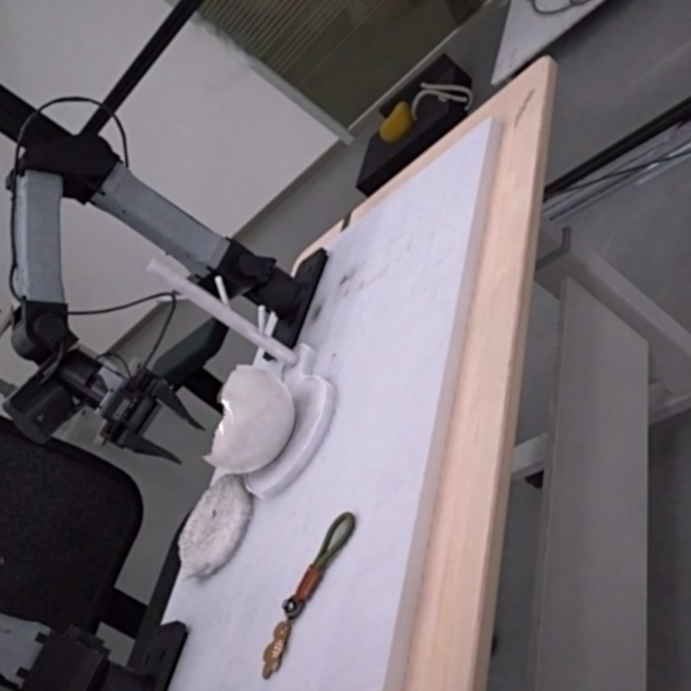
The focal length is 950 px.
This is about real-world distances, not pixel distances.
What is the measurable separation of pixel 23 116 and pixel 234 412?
173.5 centimetres

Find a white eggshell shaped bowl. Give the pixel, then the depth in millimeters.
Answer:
(263, 408), 1142 millimeters

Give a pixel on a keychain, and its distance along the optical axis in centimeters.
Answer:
(275, 653), 92.9 centimeters

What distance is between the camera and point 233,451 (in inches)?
44.65

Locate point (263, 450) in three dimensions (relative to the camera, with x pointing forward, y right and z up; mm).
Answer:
(1145, -99, -127)

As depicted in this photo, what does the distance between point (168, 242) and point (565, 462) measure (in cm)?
62.3

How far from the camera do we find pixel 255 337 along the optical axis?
4.205ft

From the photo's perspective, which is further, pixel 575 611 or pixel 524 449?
pixel 524 449

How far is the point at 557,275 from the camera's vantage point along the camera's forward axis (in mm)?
1372

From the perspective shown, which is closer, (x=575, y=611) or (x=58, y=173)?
(x=575, y=611)

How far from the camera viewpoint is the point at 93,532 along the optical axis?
6.155 ft

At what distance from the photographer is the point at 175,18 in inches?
85.49

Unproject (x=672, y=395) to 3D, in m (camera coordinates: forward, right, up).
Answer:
(1.531, 0.525, -0.080)

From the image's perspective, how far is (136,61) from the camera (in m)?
2.290

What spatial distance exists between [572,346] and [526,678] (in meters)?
0.473

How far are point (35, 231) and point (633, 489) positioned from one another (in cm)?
84.9

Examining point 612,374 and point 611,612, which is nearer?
point 611,612

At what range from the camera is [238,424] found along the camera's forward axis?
3.697 ft

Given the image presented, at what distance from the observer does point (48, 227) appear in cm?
124.1

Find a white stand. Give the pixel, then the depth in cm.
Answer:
(312, 407), 118.3 cm
